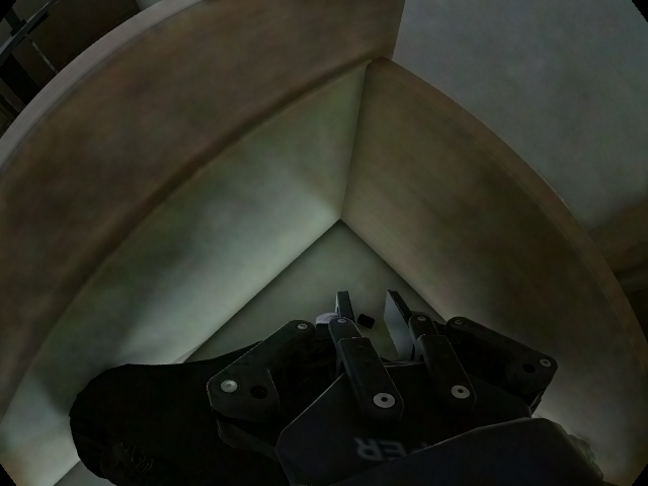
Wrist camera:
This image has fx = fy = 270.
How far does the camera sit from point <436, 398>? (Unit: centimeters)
6.9 cm from the camera.
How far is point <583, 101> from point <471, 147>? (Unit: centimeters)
They're about 26.6 cm apart.
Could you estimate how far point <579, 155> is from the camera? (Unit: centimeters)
It's roughly 20.2 cm from the lens.
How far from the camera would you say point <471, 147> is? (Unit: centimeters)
Point <471, 147> sits about 7.3 cm away.
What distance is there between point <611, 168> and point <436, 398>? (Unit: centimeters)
approx 33.6 cm
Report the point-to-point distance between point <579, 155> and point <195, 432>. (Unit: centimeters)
About 42.5 cm, straight-line.
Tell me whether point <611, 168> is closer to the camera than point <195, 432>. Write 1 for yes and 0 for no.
0
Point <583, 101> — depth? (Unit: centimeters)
Roughly 15.8 cm.
